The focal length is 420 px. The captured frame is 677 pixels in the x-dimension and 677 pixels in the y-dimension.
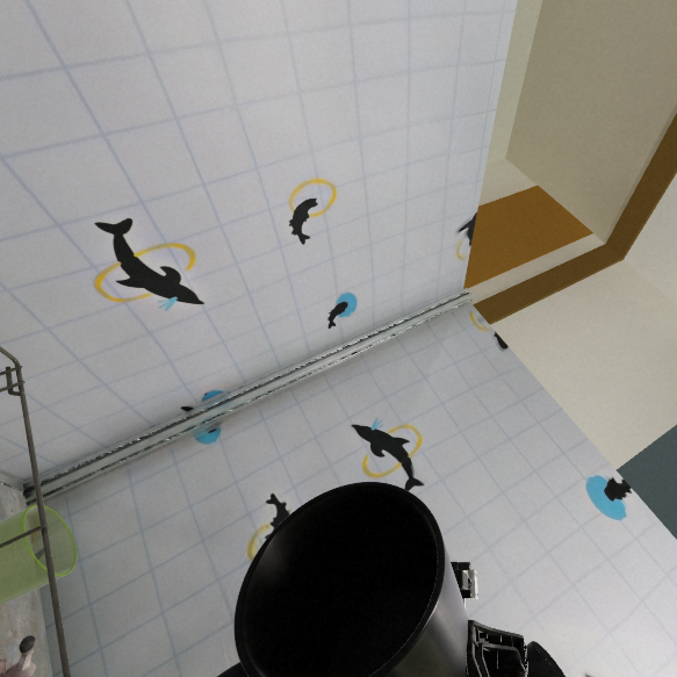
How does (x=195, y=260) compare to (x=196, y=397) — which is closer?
(x=195, y=260)

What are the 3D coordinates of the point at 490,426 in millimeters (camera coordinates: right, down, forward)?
(334, 193, 834)

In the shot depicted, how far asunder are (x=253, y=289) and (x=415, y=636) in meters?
0.679

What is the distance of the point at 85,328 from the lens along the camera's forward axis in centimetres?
69.7

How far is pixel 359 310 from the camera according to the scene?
0.919 metres

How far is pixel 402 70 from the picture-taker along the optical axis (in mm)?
594

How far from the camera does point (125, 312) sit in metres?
0.705

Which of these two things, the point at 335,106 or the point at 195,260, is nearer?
the point at 335,106

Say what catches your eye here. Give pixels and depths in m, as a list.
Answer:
- black mug (337,588): 0.220 m

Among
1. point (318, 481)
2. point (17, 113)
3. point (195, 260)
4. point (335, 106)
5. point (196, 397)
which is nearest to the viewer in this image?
point (17, 113)

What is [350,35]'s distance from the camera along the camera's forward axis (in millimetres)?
543

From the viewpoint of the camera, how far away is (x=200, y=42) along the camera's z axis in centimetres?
50.4

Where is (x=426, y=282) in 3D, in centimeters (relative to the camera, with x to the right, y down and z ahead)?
(21.7, -12.2, 94.8)

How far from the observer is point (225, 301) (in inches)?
30.01

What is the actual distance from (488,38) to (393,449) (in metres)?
0.711

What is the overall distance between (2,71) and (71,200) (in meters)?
0.127

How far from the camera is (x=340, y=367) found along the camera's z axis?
0.971m

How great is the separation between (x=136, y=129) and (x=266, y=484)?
1.933 ft
